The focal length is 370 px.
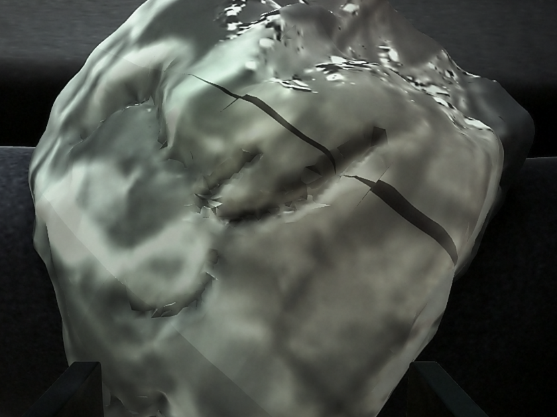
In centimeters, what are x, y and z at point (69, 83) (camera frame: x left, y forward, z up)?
(10.9, 18.5, 6.5)

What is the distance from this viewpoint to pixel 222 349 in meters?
0.12

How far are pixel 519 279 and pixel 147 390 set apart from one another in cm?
18.0

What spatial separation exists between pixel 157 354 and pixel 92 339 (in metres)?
0.03

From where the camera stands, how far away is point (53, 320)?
180 mm

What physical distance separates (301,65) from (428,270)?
9.6 cm

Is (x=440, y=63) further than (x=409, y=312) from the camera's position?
Yes

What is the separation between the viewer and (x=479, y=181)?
5.01 inches

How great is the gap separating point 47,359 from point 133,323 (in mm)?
105

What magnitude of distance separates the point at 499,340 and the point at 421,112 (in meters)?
0.13

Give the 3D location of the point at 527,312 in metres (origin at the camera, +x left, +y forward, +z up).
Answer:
(-0.124, 0.190, -0.052)

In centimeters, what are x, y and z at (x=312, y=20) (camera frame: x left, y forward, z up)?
(-1.4, 16.2, 8.3)

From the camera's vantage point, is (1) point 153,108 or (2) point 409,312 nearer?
(2) point 409,312

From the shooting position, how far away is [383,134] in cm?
12.8

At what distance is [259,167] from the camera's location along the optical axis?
125 mm

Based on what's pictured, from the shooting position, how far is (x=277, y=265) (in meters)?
0.12

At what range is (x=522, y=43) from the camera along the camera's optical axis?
0.856 ft

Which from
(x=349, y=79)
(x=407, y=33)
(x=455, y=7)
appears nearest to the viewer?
(x=349, y=79)

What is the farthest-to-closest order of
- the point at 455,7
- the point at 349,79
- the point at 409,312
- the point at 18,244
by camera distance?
the point at 455,7 > the point at 18,244 > the point at 349,79 > the point at 409,312

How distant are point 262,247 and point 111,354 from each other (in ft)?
0.23

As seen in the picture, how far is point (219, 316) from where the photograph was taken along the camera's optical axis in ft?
0.41

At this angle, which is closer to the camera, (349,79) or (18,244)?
(349,79)

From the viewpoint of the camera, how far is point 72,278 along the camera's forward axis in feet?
0.45
